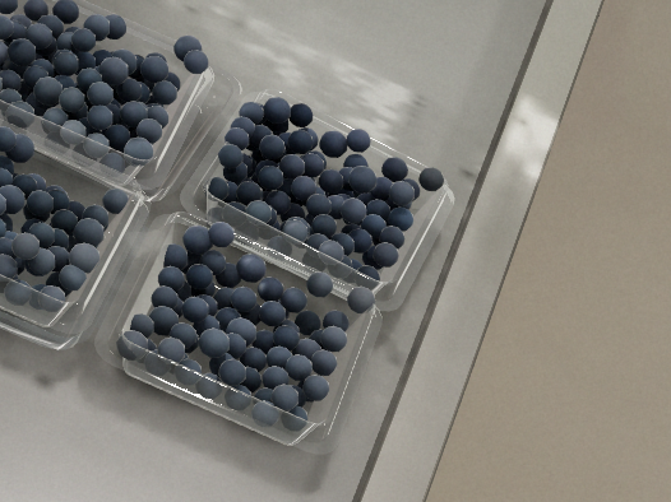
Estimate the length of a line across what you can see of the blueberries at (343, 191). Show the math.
Actual size ≈ 10.4 cm
Opposite edges: (227, 131), (411, 226)
Size in pixels = √((411 − 227)² + (226 − 131)²) = 207 px
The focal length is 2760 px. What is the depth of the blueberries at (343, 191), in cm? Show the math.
Depth = focal length × actual size / size in pixels = 2760 × 10.4 / 207 = 138.7 cm
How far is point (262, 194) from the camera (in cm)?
136.9
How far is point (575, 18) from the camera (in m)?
1.551
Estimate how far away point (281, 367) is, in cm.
129.7
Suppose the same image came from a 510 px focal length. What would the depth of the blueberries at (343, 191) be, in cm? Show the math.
Depth = focal length × actual size / size in pixels = 510 × 10.4 / 207 = 25.6 cm
